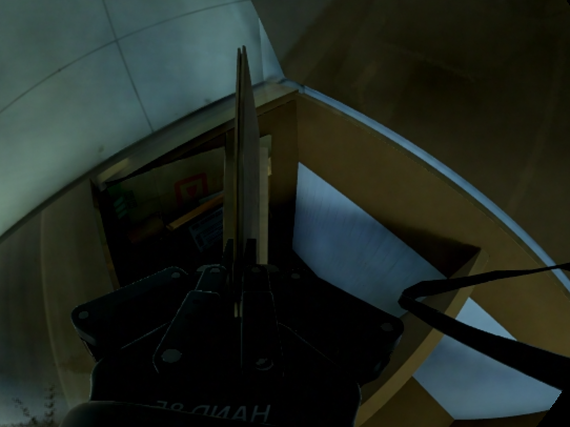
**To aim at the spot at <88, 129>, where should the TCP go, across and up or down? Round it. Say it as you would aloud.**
left by eleven inches, up by four inches

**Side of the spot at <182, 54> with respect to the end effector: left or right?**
left

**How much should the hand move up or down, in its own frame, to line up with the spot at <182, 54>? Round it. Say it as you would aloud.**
up by eight inches

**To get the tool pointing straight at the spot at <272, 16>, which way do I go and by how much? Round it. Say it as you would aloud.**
right by one inch, up by ten inches

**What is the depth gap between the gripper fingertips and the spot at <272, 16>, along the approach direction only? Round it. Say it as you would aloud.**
nine inches

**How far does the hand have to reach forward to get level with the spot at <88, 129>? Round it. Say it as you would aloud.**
eight inches

